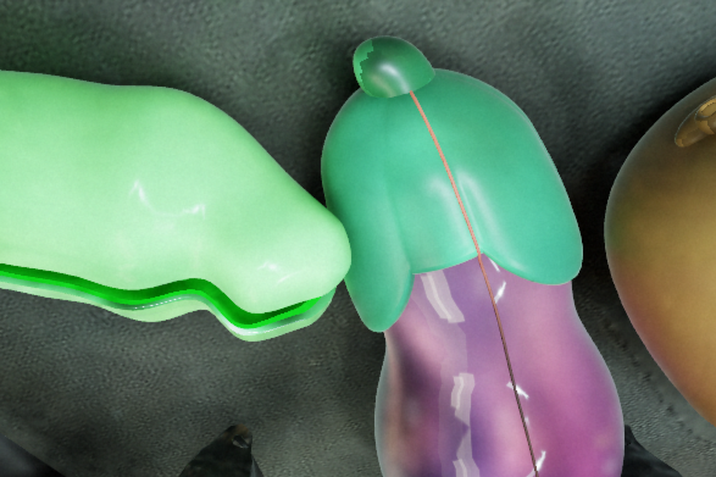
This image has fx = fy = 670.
> What's the depth of the point at (651,9) in this frame?
8.7 cm.
> Would a 2 cm advance of the TCP along its approach vector fall short of the point at (157,329)? Return a boolean.
False
> Determine whether the gripper is lined up with the point at (157,329) to a tolerance of 2 cm. Return a boolean.
False
> Does the point at (651,9) lie left or right of the jaws?
Right.
